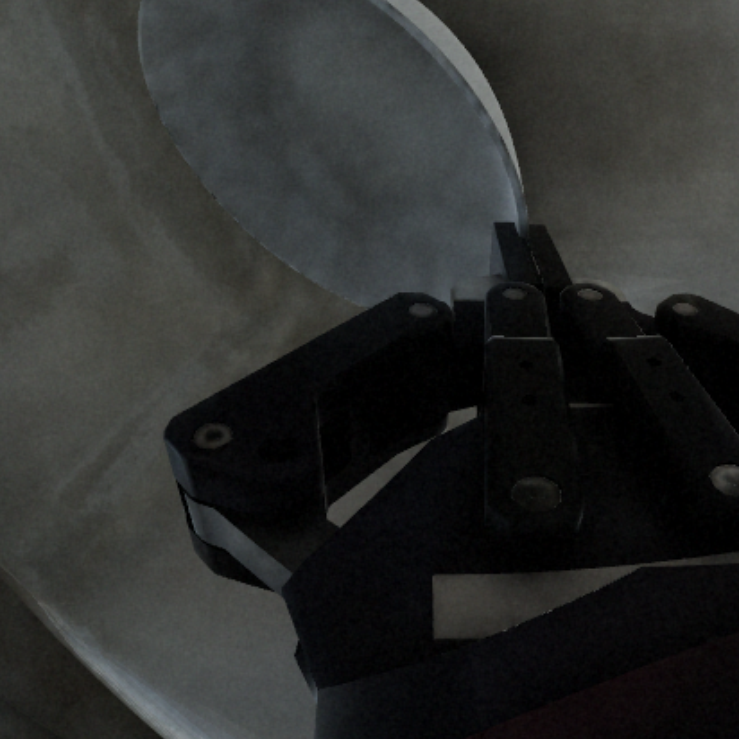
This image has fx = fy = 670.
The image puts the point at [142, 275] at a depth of 0.294 m.
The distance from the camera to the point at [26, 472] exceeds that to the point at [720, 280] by 0.085 m.
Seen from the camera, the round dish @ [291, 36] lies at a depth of 0.184 m.
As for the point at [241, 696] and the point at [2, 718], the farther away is the point at [2, 718].
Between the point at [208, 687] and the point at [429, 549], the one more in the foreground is the point at [429, 549].
